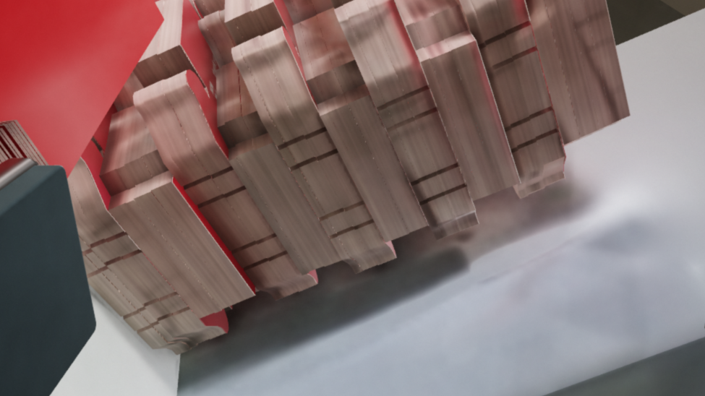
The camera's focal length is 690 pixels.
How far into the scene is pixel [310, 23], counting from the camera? 60.4 cm.
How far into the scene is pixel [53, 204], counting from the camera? 7.4 cm.
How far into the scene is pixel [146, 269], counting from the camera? 59.2 cm.
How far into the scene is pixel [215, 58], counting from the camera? 65.4 cm.
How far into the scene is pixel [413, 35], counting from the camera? 52.1 cm.
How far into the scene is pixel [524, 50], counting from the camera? 53.7 cm.
